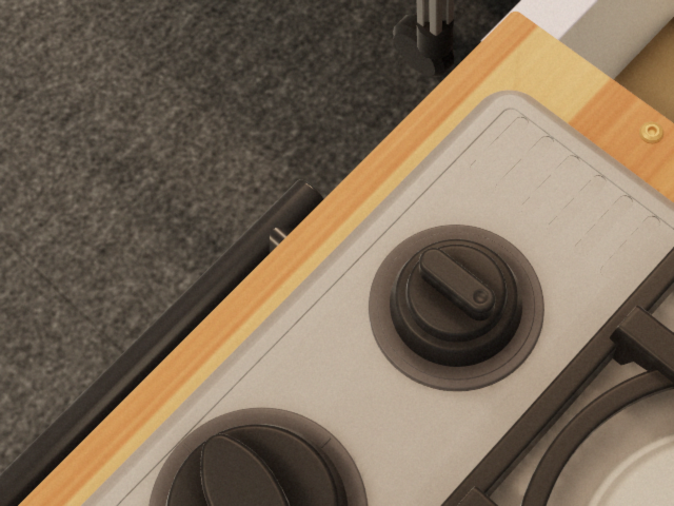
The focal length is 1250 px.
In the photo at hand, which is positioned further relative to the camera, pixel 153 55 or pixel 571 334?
pixel 153 55

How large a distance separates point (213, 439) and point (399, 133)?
11.8 cm

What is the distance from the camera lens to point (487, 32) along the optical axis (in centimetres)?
99.5

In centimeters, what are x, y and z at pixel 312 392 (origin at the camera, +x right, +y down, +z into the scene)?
(-0.7, 3.8, 34.2)

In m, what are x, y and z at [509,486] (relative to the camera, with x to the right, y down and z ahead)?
(0.045, 0.061, 0.329)

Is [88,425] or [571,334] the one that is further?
[88,425]

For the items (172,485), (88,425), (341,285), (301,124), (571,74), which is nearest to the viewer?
(172,485)

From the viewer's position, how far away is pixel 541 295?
34.6 cm

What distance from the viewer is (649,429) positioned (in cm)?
33.1

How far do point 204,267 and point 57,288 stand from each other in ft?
0.367

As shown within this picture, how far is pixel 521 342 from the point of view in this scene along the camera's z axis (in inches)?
13.41

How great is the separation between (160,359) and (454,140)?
0.420 feet

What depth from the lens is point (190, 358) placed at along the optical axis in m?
0.361

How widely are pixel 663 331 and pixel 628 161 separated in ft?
0.232

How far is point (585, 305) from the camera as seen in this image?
0.346 metres

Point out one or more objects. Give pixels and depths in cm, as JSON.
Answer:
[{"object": "knob", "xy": [447, 298], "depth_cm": 33.4}]

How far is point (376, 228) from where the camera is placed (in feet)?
1.176

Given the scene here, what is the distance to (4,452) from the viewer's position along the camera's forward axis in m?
0.894
